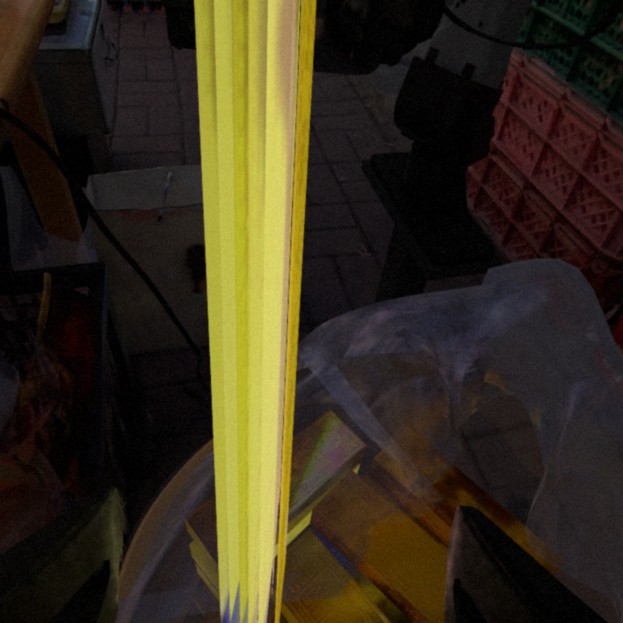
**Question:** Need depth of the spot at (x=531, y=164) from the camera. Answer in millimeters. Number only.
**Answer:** 958

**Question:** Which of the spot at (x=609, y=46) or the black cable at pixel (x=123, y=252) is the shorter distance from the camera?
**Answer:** black cable at pixel (x=123, y=252)

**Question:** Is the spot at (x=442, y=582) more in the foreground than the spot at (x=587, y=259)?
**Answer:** Yes.

